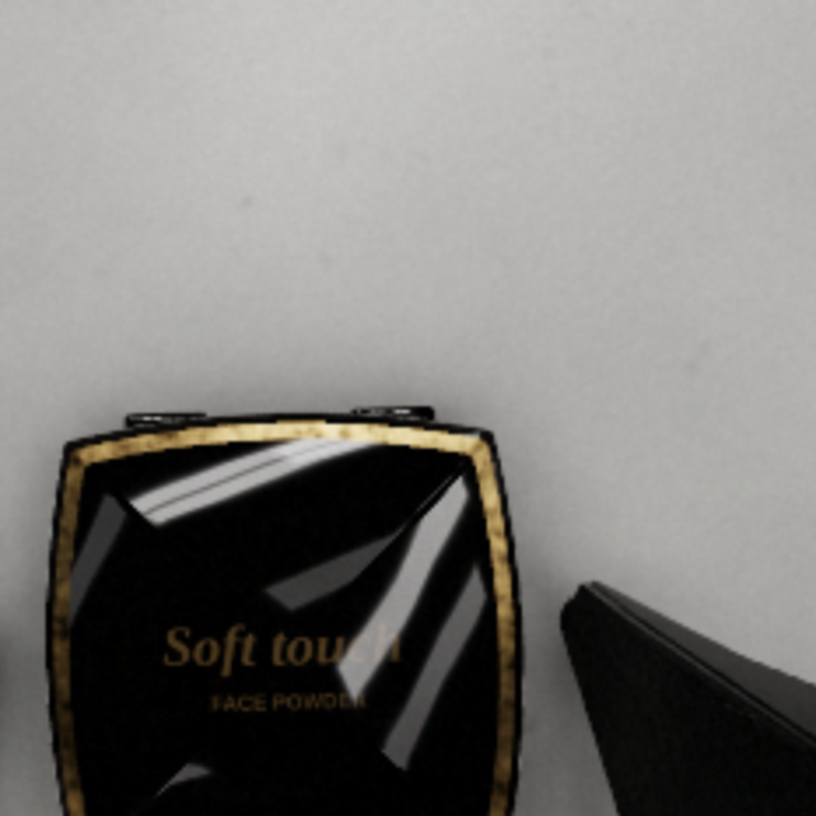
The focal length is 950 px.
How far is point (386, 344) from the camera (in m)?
0.156
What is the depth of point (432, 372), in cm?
15.5
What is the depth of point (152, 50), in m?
0.157
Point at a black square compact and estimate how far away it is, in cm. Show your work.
Position in the image: (372, 691)
Endpoints: (45, 649), (525, 649)
Apparent size = 525 − 45 = 480 px
Physical size ≈ 7.0 cm
Depth = focal length × physical size ÷ apparent size = 950 × 7.0 ÷ 480 = 13.9 cm
